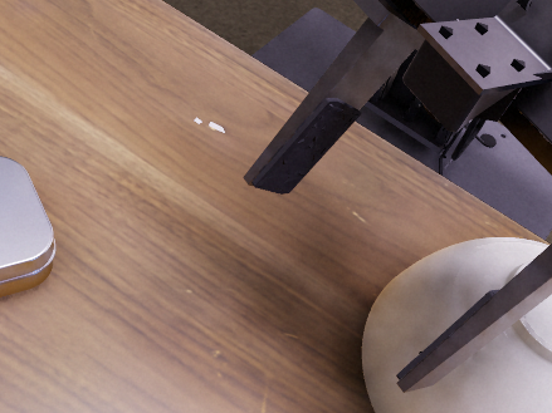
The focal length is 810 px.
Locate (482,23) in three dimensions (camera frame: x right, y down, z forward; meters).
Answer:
(0.060, -0.053, 0.237)

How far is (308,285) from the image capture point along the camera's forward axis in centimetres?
39.0

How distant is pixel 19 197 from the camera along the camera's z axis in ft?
1.173

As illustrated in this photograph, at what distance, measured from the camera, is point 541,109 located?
234mm

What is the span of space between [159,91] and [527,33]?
25.3 cm

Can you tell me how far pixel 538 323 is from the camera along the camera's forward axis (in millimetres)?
326

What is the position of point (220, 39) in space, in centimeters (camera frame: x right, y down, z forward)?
(-3.2, -9.9, 48.8)

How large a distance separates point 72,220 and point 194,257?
59 mm

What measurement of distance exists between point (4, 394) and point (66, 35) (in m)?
0.217

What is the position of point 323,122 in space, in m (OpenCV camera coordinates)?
(0.017, -0.030, 0.295)

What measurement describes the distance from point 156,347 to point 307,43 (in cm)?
106.6

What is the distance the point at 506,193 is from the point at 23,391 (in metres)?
1.027

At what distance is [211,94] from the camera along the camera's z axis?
1.499 feet

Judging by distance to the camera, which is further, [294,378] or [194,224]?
[194,224]

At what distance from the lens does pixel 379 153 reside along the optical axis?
0.457 metres

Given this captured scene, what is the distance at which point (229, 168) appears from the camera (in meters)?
0.425

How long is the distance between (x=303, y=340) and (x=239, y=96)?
0.516ft

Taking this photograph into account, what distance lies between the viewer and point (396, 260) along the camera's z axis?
0.411 meters

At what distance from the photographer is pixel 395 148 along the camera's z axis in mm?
463
